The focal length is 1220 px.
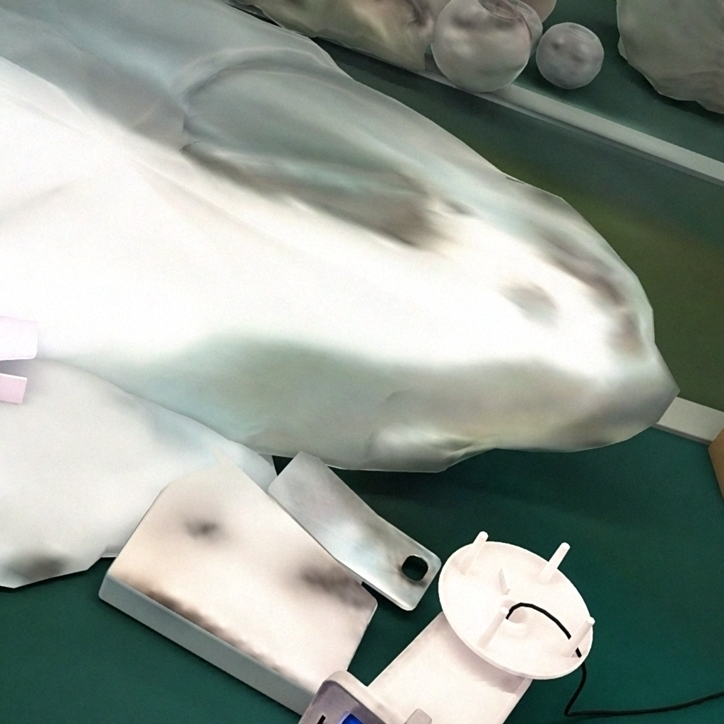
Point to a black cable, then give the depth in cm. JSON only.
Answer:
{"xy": [572, 700], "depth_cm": 64.3}

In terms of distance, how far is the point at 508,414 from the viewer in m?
0.73

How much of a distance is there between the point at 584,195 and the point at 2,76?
2.084 feet

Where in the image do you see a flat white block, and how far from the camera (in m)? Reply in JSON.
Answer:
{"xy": [230, 601], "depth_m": 0.619}

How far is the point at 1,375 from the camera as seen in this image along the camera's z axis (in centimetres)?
62.6

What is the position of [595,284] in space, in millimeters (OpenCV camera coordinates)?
(141, -47, 740)

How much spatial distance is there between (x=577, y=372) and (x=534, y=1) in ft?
2.49

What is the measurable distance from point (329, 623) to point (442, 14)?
2.499 ft

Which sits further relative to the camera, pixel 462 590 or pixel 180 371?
pixel 180 371

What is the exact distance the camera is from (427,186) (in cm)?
73.7

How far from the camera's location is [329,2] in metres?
1.18

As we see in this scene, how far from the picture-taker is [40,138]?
2.214 ft

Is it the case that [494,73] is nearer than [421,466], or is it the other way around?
[421,466]

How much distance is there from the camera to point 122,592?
60.8 centimetres

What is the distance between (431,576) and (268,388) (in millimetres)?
142

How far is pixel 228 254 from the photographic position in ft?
2.28

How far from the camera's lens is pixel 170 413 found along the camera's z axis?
2.265 ft

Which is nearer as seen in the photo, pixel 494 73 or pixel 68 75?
pixel 68 75

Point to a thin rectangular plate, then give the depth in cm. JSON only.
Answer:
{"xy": [380, 555], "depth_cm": 69.0}

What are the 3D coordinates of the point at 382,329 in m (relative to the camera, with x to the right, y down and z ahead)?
(0.012, -0.019, 0.705)
